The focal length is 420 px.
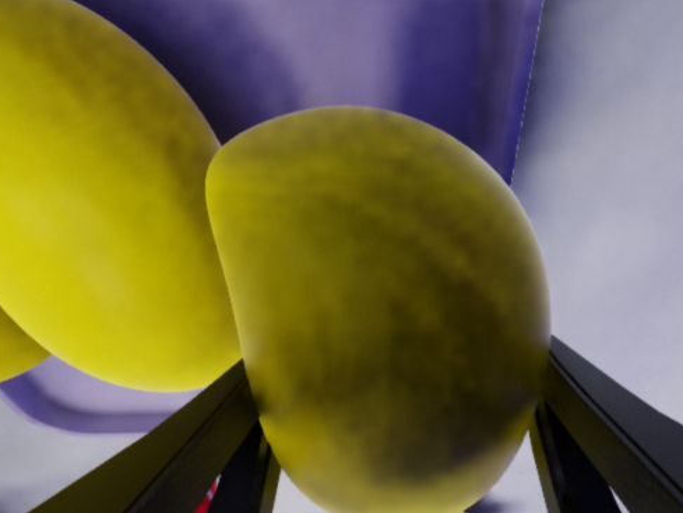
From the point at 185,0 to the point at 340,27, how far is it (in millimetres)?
38

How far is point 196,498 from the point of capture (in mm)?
67

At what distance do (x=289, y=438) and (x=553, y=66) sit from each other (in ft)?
0.357

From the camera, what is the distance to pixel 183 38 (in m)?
0.109

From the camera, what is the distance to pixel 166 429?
72 mm

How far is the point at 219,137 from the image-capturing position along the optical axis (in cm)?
12.8

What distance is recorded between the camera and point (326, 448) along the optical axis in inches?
2.94

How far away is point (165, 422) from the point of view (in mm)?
74

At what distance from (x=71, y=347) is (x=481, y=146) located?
0.114 metres

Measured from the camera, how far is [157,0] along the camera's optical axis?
103mm

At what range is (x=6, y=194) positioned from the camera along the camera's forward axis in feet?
0.269

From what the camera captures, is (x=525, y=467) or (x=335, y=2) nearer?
(x=335, y=2)

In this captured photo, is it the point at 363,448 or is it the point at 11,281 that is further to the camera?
the point at 11,281

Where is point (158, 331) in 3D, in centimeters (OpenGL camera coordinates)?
(-4.0, -1.6, -10.7)

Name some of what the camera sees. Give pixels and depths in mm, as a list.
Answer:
- yellow mango (335, 312): 56 mm

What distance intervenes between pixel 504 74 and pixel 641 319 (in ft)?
0.440

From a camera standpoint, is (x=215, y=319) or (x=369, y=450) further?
(x=215, y=319)

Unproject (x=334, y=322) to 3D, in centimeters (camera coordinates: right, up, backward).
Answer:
(0.0, -0.8, -5.7)
